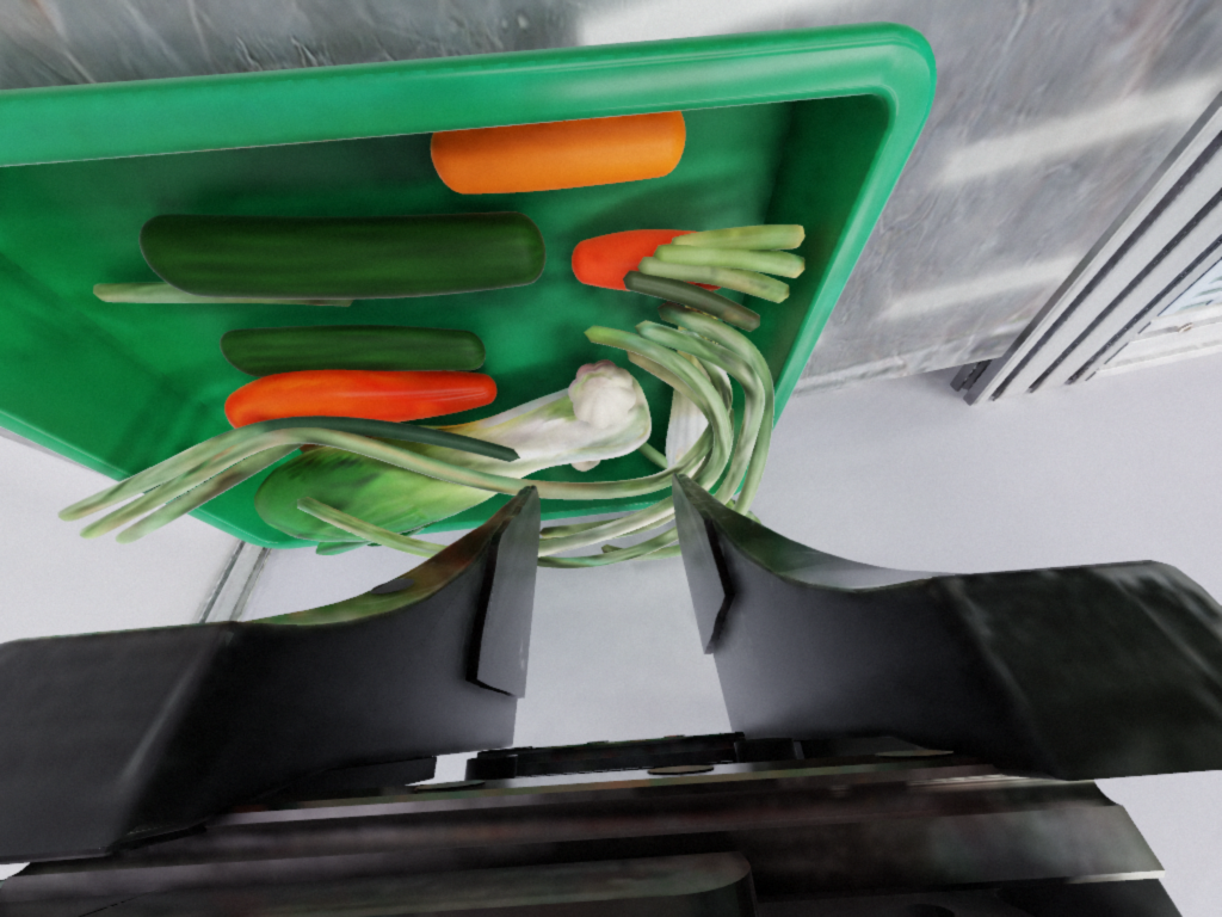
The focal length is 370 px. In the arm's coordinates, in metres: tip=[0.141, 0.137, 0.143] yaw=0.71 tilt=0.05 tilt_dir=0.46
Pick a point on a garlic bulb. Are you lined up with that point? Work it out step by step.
Garlic bulb: at (602, 381)
Spot straight below the gripper: (585, 301)
Gap right in the picture ≈ 0.003 m
Gap up in the picture ≈ -0.008 m
Picture right, in the arm's axes = (cos(yaw), sin(yaw)) = (cos(0.71), sin(0.71)) = (0.758, 0.652)
Picture up, in the arm's axes = (-sin(yaw), cos(yaw)) = (-0.652, 0.758)
Move = gap right × picture right + gap up × picture up = 0.003 × (0.758, 0.652) + (-0.008) × (-0.652, 0.758) = (0.007, -0.004) m
New position = tip + move = (0.141, 0.137) + (0.007, -0.004) = (0.148, 0.133) m
Length of the move = √(0.007² + (-0.004)²) = 0.008 m
Lined up (within 0.02 m)? 0.008 < 0.02, so yes
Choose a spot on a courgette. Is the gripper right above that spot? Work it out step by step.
Courgette: at (239, 351)
Spot straight below the gripper: (585, 301)
Gap right in the picture ≈ -0.179 m
Gap up in the picture ≈ 0.006 m (measured in the arm's xy plane; from this camera angle, the point appears below the landing spot)
Picture right, in the arm's axes = (cos(yaw), sin(yaw)) = (cos(0.71), sin(0.71)) = (0.758, 0.652)
Picture up, in the arm's axes = (-sin(yaw), cos(yaw)) = (-0.652, 0.758)
Move = gap right × picture right + gap up × picture up = -0.179 × (0.758, 0.652) + 0.006 × (-0.652, 0.758) = (-0.140, -0.112) m
New position = tip + move = (0.141, 0.137) + (-0.140, -0.112) = (0.001, 0.025) m
Length of the move = √((-0.140)² + (-0.112)²) = 0.179 m
Lined up (within 0.02 m)? 0.179 ≥ 0.02, so no
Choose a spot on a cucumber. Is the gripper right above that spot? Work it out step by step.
Cucumber: at (477, 241)
Spot straight below the gripper: (585, 301)
Gap right in the picture ≈ -0.041 m
Gap up in the picture ≈ 0.049 m
Picture right, in the arm's axes = (cos(yaw), sin(yaw)) = (cos(0.71), sin(0.71)) = (0.758, 0.652)
Picture up, in the arm's axes = (-sin(yaw), cos(yaw)) = (-0.652, 0.758)
Move = gap right × picture right + gap up × picture up = -0.041 × (0.758, 0.652) + 0.049 × (-0.652, 0.758) = (-0.063, 0.010) m
New position = tip + move = (0.141, 0.137) + (-0.063, 0.010) = (0.078, 0.147) m
Length of the move = √((-0.063)² + 0.010²) = 0.064 m
Lined up (within 0.02 m)? 0.064 ≥ 0.02, so no
